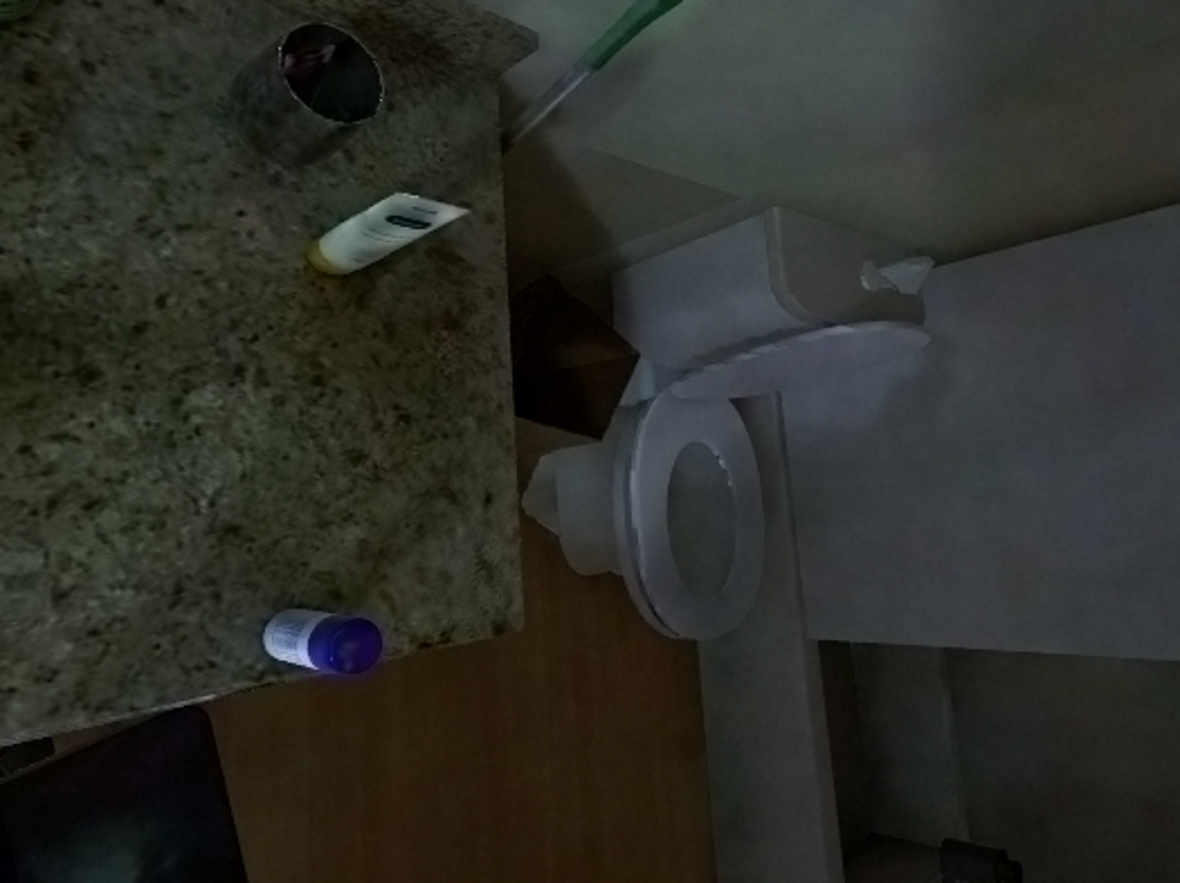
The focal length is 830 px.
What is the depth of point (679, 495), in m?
1.885
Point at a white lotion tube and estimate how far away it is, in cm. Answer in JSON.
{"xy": [380, 219], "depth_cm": 60.4}
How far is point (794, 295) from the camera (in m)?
1.342
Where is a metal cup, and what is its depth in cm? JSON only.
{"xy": [349, 68], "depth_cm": 65.5}
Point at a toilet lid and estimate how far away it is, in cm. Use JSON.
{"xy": [810, 349], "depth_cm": 143.7}
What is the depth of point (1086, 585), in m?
1.529
